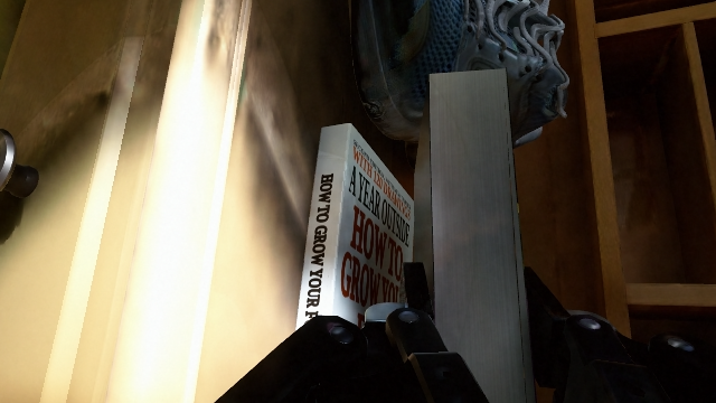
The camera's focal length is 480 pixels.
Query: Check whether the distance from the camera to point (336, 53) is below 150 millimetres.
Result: no
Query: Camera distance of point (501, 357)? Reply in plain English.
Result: That's 137 millimetres.
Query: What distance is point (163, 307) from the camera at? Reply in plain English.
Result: It's roughly 145 millimetres from the lens.
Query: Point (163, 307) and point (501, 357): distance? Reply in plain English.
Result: That's roughly 102 millimetres.
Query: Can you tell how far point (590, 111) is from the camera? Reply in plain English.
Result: 472 millimetres or so.
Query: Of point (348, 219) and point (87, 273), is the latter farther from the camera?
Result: no
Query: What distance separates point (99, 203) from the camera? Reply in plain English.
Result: Estimated at 179 millimetres.
